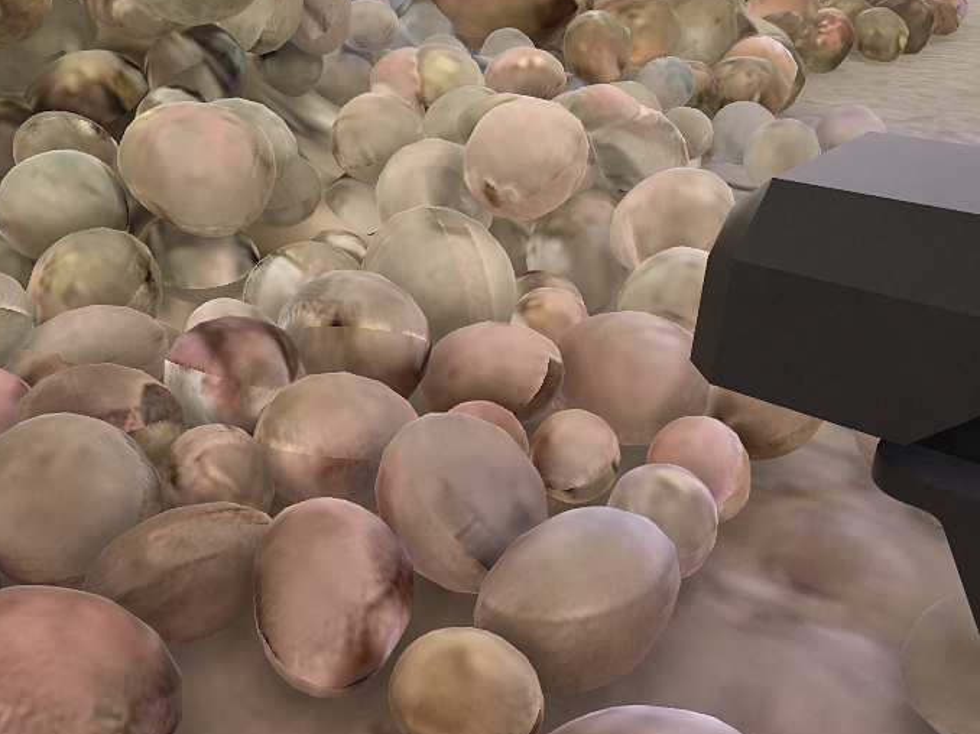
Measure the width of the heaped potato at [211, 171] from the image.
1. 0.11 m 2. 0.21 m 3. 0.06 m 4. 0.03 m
3
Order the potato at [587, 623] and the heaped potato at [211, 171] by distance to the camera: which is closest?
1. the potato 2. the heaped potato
1
